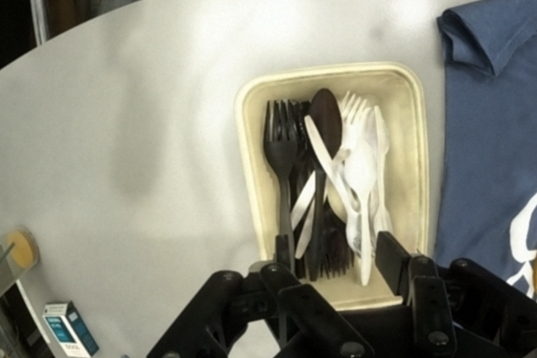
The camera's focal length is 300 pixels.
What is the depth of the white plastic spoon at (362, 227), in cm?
28.6
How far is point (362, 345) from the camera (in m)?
0.072
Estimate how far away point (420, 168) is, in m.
0.232
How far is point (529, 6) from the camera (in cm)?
19.1
